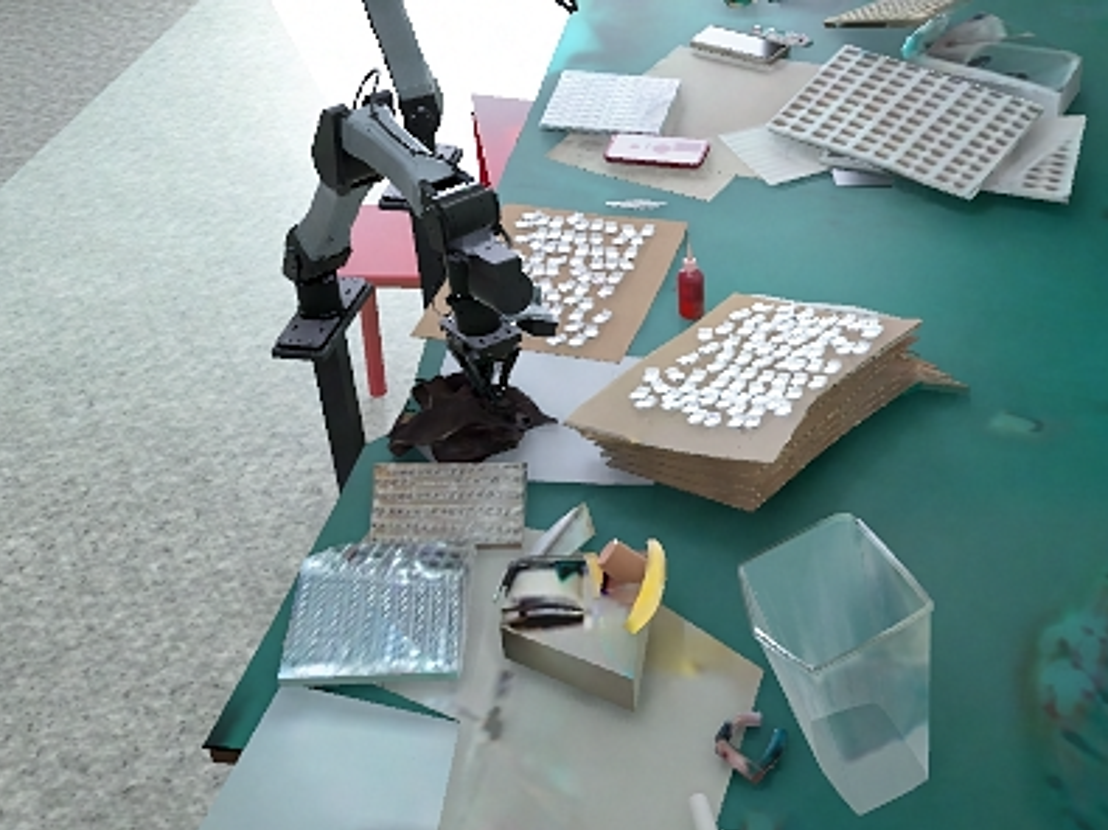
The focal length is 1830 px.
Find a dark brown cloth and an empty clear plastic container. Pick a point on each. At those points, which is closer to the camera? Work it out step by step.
Dark brown cloth: at (478, 424), depth ≈ 240.1 cm
Empty clear plastic container: at (828, 632), depth ≈ 207.6 cm
Compare the depths: 207.6 < 240.1
Closer: empty clear plastic container
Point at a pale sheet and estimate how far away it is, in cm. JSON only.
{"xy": [340, 775], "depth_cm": 195.8}
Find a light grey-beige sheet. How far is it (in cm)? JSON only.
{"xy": [542, 744], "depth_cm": 199.3}
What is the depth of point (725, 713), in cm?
202.7
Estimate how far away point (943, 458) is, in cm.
240.0
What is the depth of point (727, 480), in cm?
227.5
